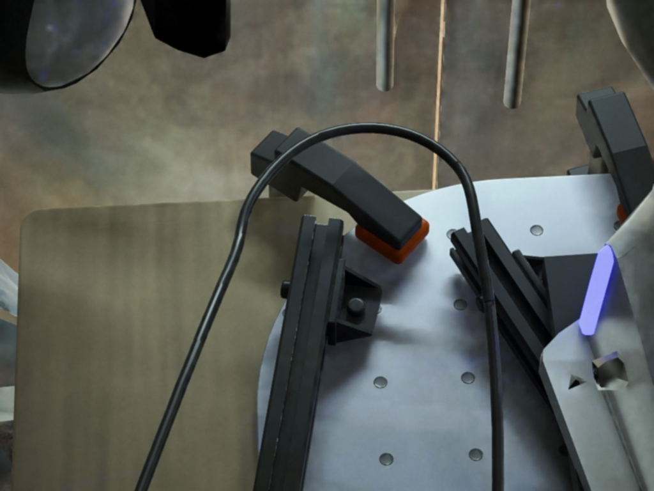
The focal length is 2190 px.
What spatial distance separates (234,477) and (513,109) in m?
0.644

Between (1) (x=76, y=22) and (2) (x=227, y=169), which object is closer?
(1) (x=76, y=22)

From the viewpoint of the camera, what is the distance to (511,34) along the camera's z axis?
1.450 m

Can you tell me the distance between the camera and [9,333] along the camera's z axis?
1.590 meters

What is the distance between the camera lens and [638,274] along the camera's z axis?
35.01 inches

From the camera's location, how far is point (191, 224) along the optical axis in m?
1.069

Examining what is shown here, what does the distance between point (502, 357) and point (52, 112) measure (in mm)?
743

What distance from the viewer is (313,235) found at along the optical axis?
1.030 meters

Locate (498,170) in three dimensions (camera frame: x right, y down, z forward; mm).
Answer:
(128, -56, 1639)

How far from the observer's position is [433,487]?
38.43 inches

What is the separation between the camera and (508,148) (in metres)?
1.613

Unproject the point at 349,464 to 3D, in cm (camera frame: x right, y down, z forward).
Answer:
(1.0, 9.8, 98.3)

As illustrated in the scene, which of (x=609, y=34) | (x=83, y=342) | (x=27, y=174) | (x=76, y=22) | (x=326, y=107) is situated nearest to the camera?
(x=76, y=22)

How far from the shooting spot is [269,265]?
1.055 m

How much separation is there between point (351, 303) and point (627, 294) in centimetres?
16.6

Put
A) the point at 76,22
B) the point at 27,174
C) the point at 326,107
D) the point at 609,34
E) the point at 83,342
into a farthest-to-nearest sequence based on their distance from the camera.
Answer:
1. the point at 27,174
2. the point at 326,107
3. the point at 609,34
4. the point at 83,342
5. the point at 76,22

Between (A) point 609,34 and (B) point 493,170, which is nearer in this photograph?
(A) point 609,34

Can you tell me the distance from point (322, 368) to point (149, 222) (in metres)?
0.128

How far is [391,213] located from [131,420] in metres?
0.156

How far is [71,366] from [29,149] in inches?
28.58

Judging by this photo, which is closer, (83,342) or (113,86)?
(83,342)

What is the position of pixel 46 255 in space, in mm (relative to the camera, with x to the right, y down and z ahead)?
(-136, 5, 1059)

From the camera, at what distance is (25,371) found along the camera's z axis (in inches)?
40.24
